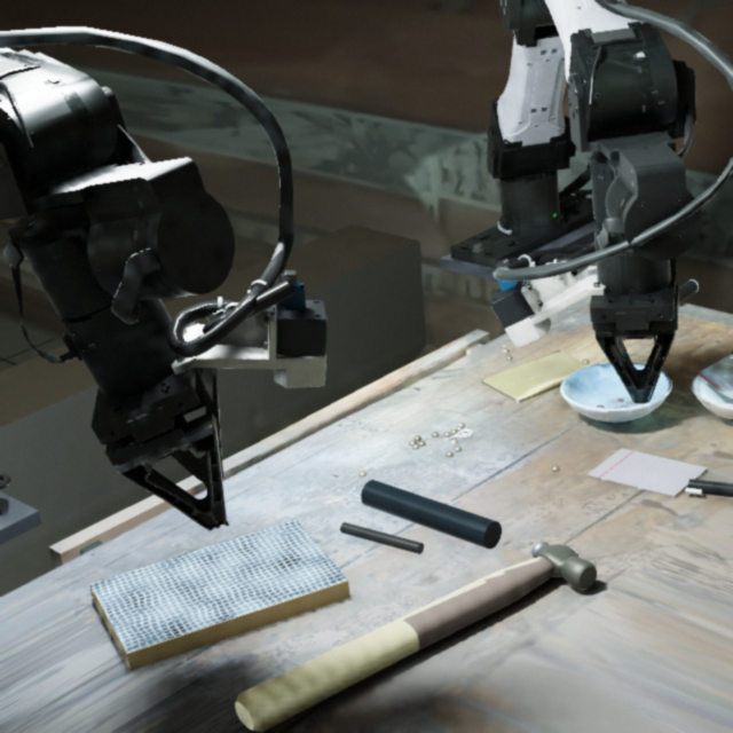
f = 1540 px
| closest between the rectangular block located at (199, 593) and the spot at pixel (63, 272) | spot at pixel (63, 272) |
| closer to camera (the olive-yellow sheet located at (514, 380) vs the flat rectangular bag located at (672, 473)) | flat rectangular bag |
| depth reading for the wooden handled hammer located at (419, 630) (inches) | 39.5 |
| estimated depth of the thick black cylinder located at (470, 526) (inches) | 43.9 |
